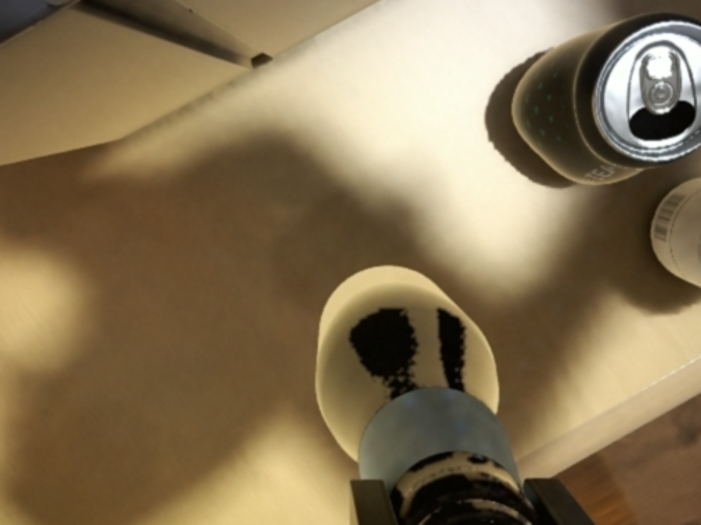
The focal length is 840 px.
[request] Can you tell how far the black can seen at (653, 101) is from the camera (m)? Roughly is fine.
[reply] 0.34
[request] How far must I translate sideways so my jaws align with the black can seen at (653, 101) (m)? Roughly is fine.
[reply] right: 0.11
